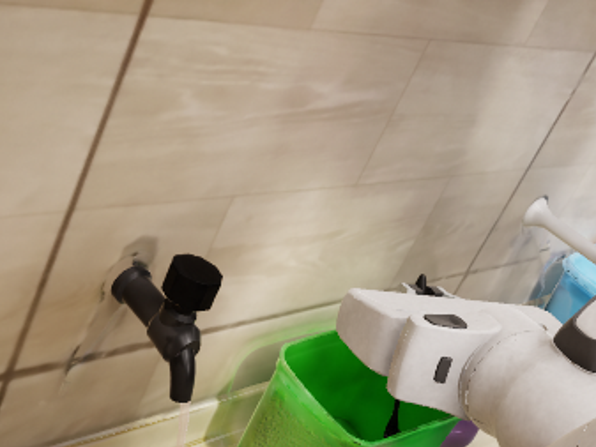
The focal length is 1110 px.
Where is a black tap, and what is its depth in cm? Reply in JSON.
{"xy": [175, 322], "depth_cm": 70.8}
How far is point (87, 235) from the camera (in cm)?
68.3
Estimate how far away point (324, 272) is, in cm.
92.9
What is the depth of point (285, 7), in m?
0.677
